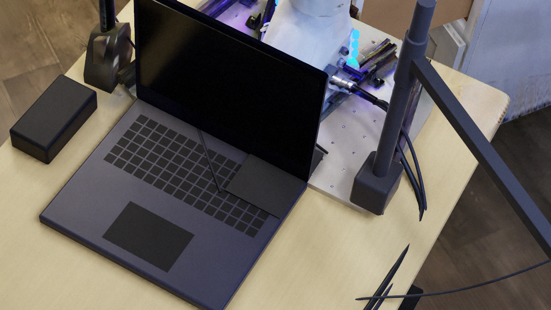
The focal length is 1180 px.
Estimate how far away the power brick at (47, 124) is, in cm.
198.9
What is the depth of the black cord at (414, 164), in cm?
200.2
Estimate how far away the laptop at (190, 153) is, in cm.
181.0
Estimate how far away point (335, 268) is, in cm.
184.8
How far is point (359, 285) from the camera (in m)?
1.83
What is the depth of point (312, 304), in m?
1.81
